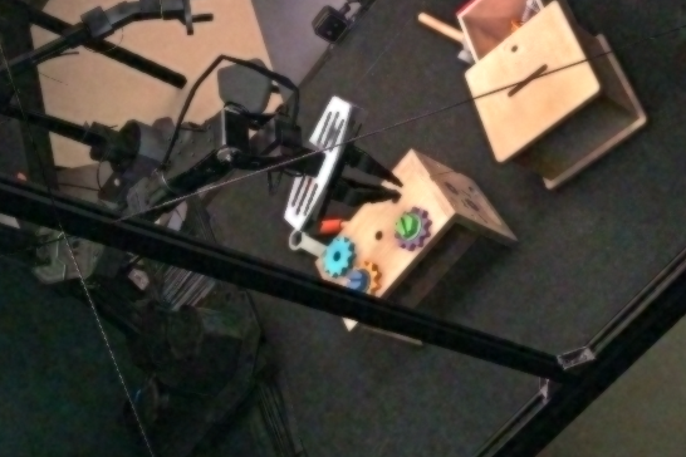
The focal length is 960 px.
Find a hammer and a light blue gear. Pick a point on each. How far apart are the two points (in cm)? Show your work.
Hammer: at (456, 35), depth: about 138.0 cm
Light blue gear: at (344, 252), depth: about 122.2 cm
Difference in the image plane: about 33.6 cm
Depth difference = 138.0 - 122.2 = 15.8 cm
Distance = sqrt(difference in the image plane^2 + depth difference^2) = sqrt(33.6^2 + 15.8^2) = 37.1 cm
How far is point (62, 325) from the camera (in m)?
1.590
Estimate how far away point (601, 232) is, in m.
1.117
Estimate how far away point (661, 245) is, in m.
1.055
